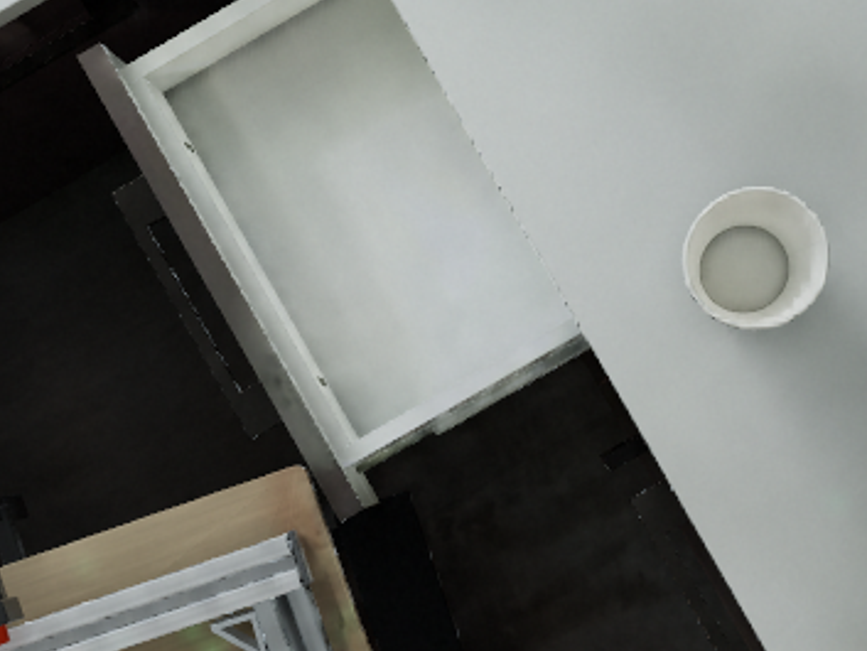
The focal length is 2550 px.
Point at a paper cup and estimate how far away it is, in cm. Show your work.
Position in the image: (735, 268)
Edge pixels: (682, 257), (829, 257)
Apparent size = 829 − 682 = 147 px
Real size ≈ 9.0 cm
Depth = focal length × real size / apparent size = 2550 × 9.0 / 147 = 156.1 cm
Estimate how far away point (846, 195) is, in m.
1.688
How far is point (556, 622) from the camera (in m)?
2.564
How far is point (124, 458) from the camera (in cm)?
260.3
